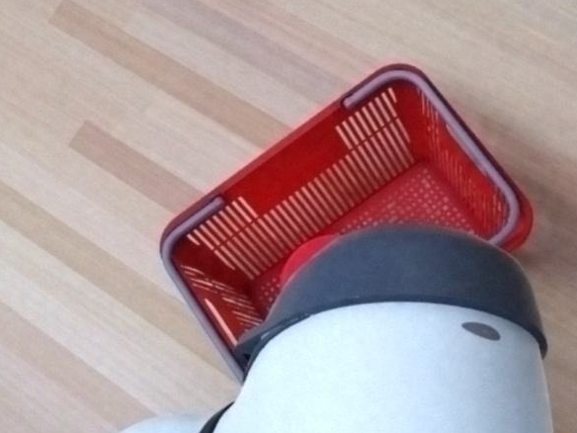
* **the spot at pixel (38, 137) or the red basket at pixel (300, 162) in front:** the red basket at pixel (300, 162)
* **estimated depth of the spot at pixel (69, 232):** 1.217 metres
* **the spot at pixel (493, 63) camera range:** 1.150 metres
* **camera range to the spot at pixel (126, 372):** 1.154 metres
* **the spot at pixel (550, 106) distance from viewpoint:** 1.122 metres
* **the spot at pixel (79, 149) depth (from camera):** 1.244 metres
